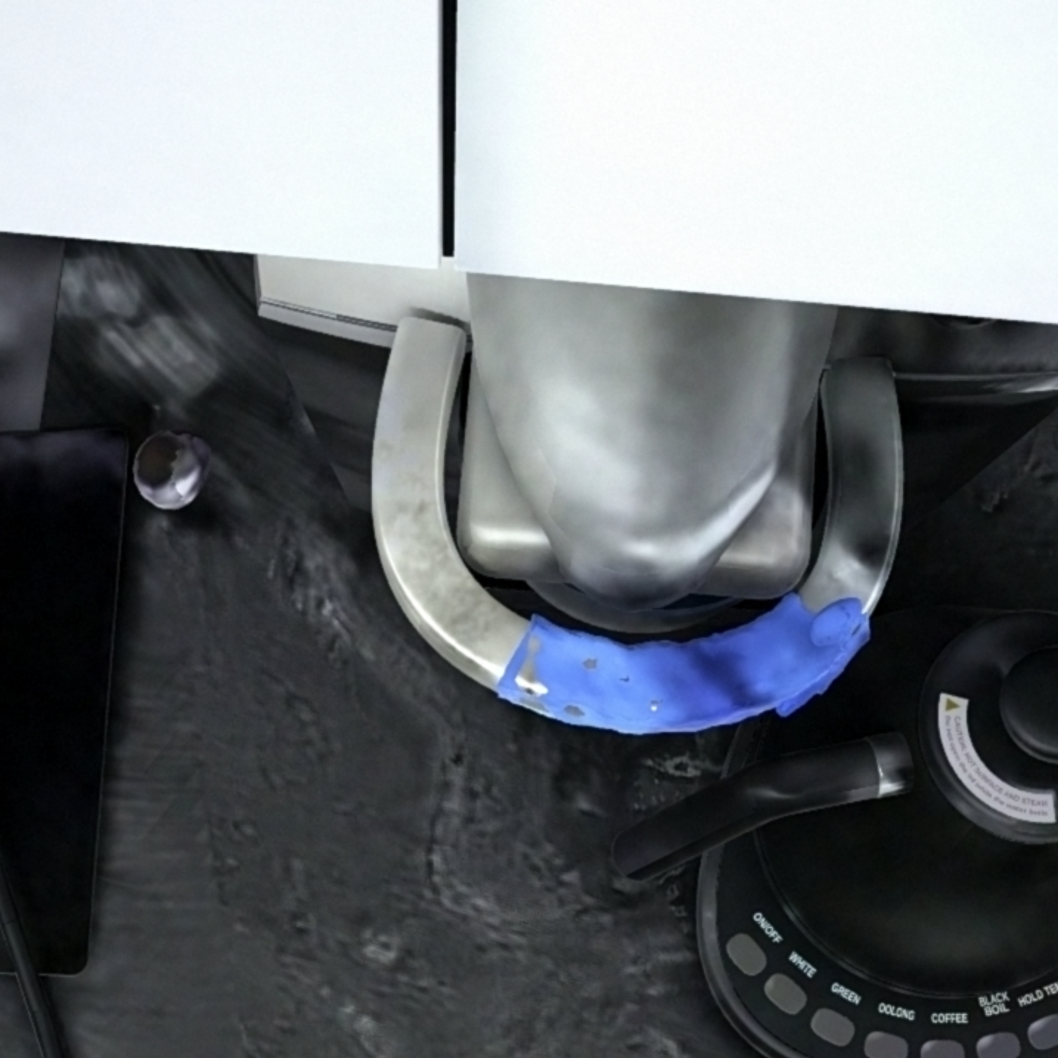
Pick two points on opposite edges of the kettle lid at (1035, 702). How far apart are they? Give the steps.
True size ≈ 7.4 cm
Endpoints: (1035, 610), (1035, 842)
Size in the image = 842 − 610 = 232 px
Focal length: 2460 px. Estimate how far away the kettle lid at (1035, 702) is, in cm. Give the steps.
Depth = focal length × true size ÷ size in the image = 2460 × 7.4 ÷ 232 = 78.5 cm
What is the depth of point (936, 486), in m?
0.88
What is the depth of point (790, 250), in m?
0.51
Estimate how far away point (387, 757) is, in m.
0.96
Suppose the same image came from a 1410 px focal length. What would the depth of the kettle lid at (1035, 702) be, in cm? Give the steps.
Depth = focal length × true size ÷ size in the image = 1410 × 7.4 ÷ 232 = 45.0 cm
